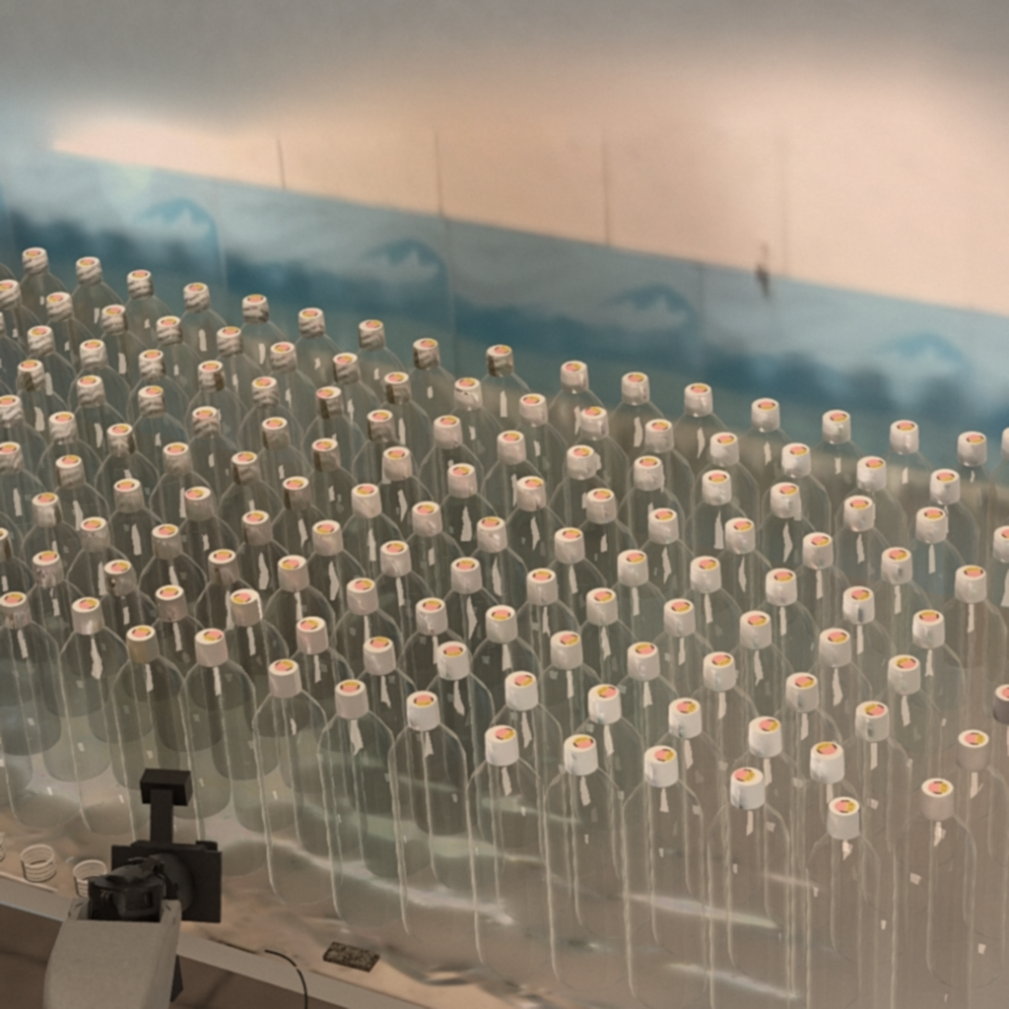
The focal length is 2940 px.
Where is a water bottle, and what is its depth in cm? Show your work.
Pixel: (751, 851)
Opposite edges: (708, 888), (789, 888)
Apparent size = 789 - 708 = 81 px
Actual size ~ 6.9 cm
Depth = focal length * actual size / apparent size = 2940 * 6.9 / 81 = 250.4 cm
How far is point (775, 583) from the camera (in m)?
2.744
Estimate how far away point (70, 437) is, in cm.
310.1
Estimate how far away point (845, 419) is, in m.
3.000
